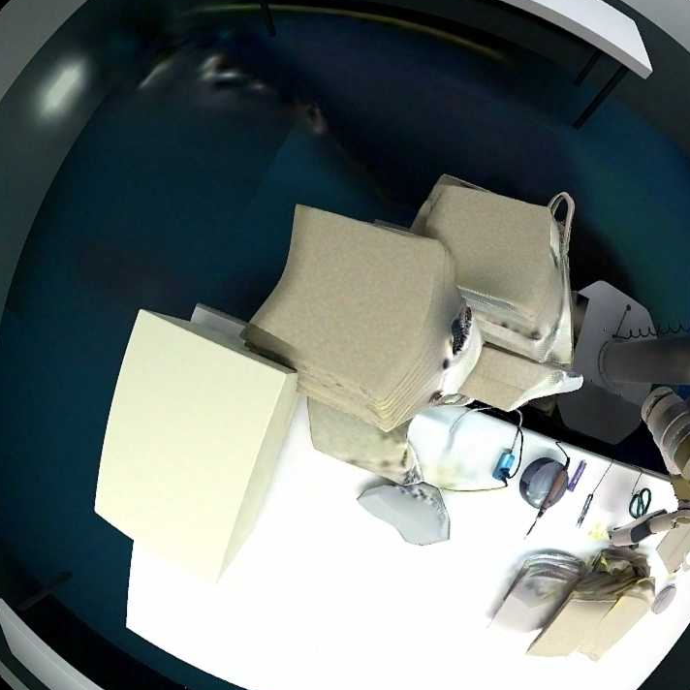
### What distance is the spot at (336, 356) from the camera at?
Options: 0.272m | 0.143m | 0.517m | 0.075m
0.517m

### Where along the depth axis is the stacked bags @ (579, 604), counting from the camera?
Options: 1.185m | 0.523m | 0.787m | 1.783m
0.523m

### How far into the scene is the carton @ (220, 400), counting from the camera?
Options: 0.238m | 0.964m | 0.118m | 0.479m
0.479m

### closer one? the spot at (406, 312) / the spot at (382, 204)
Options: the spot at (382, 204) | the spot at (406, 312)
the spot at (406, 312)

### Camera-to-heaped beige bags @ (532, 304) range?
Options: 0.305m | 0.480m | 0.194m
0.480m

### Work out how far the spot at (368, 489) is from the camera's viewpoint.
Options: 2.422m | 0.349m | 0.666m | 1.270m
0.666m

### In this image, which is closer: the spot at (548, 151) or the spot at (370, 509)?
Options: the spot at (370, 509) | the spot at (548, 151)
the spot at (370, 509)

